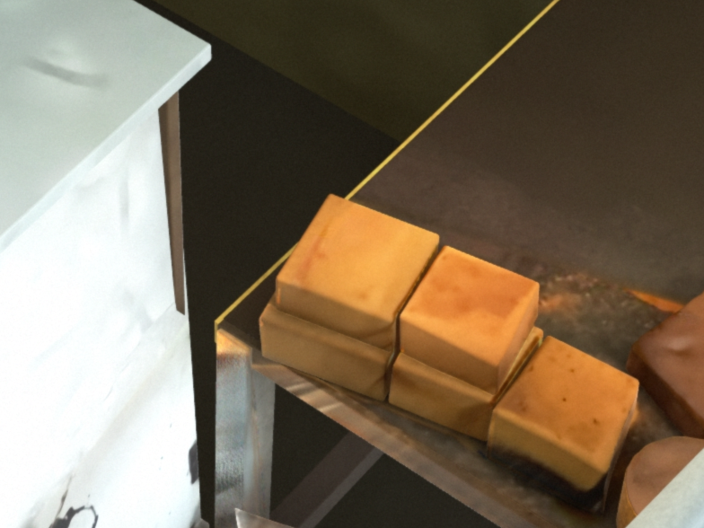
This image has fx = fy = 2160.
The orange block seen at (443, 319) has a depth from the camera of 221 cm.
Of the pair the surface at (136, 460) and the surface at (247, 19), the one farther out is the surface at (247, 19).
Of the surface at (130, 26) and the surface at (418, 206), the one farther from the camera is the surface at (418, 206).
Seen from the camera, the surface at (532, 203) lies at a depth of 249 cm.
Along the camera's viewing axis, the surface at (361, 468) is 284 cm out.
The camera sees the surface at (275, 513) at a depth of 277 cm.
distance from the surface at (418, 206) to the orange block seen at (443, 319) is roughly 29 cm
